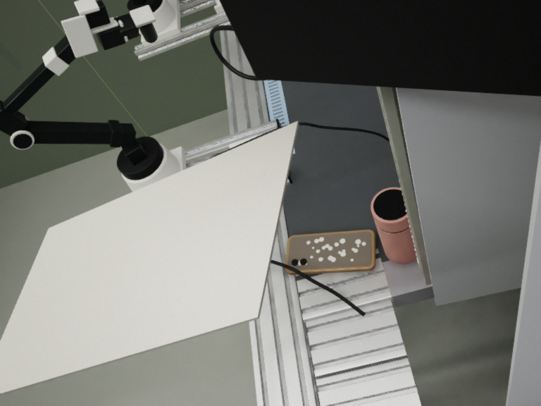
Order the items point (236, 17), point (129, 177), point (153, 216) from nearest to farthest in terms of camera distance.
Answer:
point (236, 17), point (153, 216), point (129, 177)

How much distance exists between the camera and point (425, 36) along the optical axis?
0.36 meters

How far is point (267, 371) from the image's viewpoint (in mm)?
805

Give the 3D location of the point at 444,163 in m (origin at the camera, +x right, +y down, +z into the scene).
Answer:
(0.178, -0.040, 0.535)

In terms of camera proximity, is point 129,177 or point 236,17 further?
point 129,177

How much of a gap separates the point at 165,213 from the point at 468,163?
31.5 centimetres

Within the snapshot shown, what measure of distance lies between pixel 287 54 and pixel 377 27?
3.40 inches

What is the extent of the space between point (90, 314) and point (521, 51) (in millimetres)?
429

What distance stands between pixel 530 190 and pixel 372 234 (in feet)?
0.99

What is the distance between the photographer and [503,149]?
20.75 inches

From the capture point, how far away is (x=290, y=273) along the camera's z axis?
87.5cm

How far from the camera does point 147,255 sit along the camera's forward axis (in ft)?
1.68

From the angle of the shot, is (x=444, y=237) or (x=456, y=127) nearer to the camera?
(x=456, y=127)

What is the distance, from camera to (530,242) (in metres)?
0.29

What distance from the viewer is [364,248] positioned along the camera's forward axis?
2.797 feet

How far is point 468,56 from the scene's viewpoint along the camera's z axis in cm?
35.6

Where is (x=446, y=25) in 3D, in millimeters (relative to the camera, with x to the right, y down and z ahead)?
(115, -116, 342)
